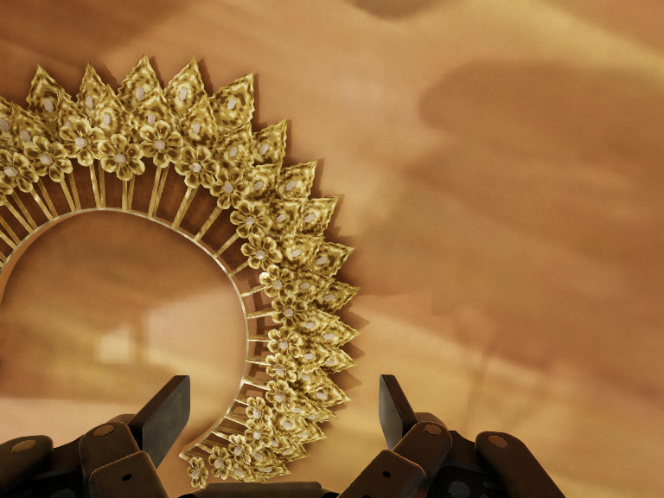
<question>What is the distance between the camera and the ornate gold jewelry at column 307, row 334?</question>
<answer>I'd say 20.5 centimetres.</answer>
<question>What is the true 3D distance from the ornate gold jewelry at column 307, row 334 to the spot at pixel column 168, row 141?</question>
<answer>I'd say 14.5 centimetres.</answer>
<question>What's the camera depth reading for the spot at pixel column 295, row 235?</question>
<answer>About 19.3 centimetres.</answer>
